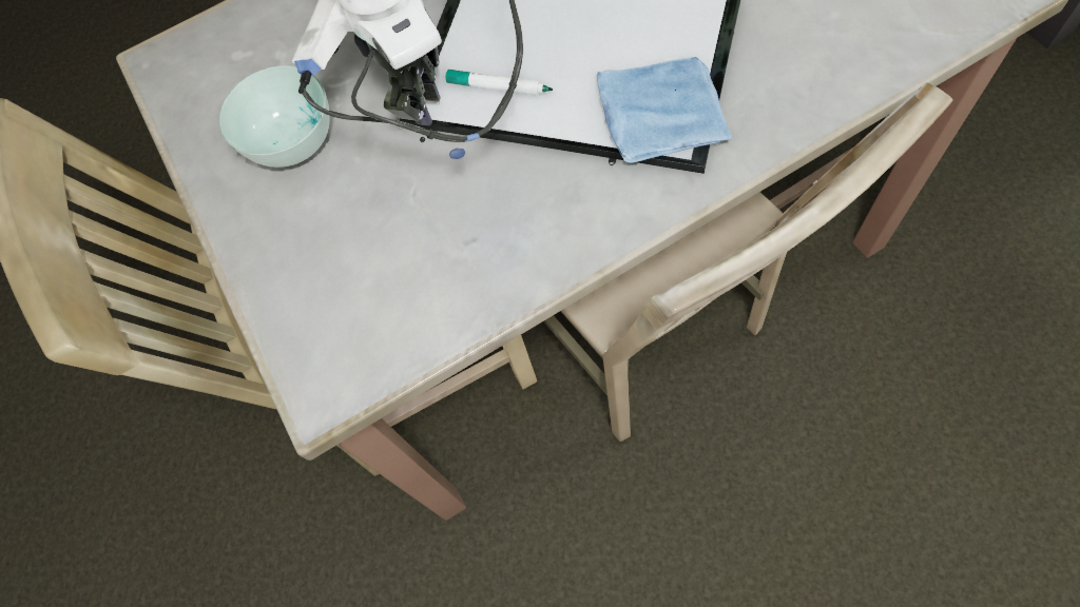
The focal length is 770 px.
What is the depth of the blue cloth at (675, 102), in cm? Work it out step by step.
Real span ≈ 15.5 cm
Opposite edges: (605, 119), (716, 93)
Span in the image = sqrt((716 - 605)^2 + (119 - 93)^2) = 114 px
Depth = focal length * real span / span in the image = 770 * 15.5 / 114 = 104.7 cm
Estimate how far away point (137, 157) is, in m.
2.111
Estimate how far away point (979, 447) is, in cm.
157.3
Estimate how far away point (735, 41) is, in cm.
110.8
